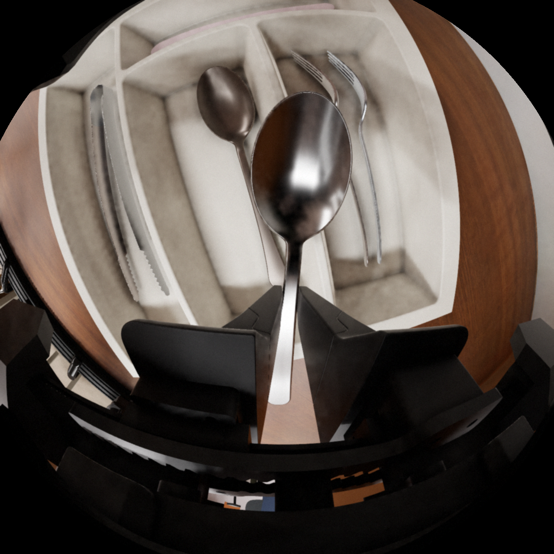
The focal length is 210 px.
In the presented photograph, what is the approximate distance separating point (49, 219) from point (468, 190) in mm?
505

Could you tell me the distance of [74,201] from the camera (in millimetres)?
125

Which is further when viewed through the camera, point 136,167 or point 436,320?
point 436,320

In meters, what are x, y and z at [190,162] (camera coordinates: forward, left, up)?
(0.147, 0.071, 0.093)

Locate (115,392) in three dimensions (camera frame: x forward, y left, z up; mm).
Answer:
(256, 280, -201)

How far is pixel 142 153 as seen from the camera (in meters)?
0.108

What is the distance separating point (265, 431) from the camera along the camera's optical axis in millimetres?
307

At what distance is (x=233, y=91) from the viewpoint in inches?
4.38

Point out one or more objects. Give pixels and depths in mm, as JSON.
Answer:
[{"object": "silver fork", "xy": [359, 87], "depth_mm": 106}, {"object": "silver spoon", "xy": [289, 149], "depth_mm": 74}]

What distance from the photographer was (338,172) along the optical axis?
0.077 meters

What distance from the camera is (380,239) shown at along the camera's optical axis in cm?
15.7

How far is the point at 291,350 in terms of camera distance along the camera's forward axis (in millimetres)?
120

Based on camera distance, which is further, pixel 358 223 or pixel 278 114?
pixel 358 223

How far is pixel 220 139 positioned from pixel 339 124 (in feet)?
0.385

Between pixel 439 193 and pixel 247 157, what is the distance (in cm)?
14.7

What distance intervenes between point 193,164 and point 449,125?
0.826ft

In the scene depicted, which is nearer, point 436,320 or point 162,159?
point 162,159

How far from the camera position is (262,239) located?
16.9cm
